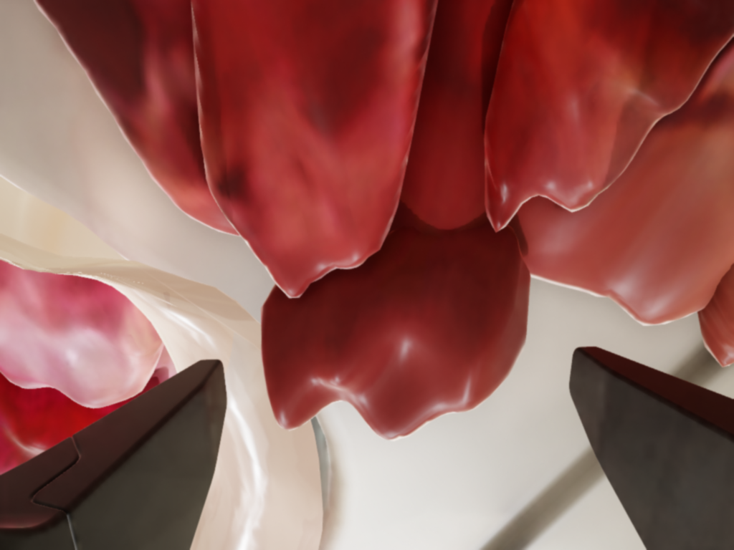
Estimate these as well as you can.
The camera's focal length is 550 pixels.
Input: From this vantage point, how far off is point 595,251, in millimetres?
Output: about 136mm
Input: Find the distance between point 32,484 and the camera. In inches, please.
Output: about 2.5in
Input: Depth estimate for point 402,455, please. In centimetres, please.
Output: about 19.7cm
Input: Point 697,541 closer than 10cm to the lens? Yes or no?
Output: yes
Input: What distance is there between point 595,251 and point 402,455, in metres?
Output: about 0.102m
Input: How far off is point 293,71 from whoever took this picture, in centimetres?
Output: about 9.8cm
